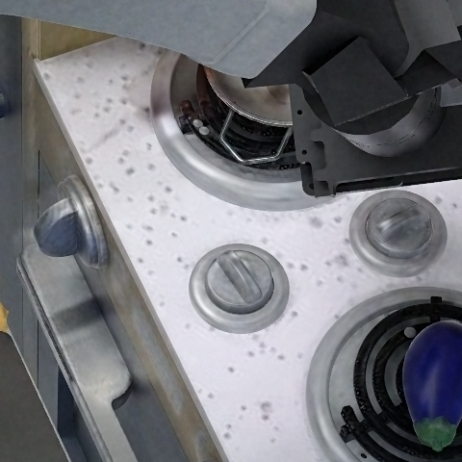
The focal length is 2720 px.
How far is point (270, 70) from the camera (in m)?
1.166
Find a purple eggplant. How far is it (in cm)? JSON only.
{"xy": [437, 370], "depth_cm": 139.5}
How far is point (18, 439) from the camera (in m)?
1.338
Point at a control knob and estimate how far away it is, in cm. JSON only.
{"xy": [54, 235], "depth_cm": 153.4}
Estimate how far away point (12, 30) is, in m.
1.570
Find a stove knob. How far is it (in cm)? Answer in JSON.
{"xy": [246, 294], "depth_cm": 144.9}
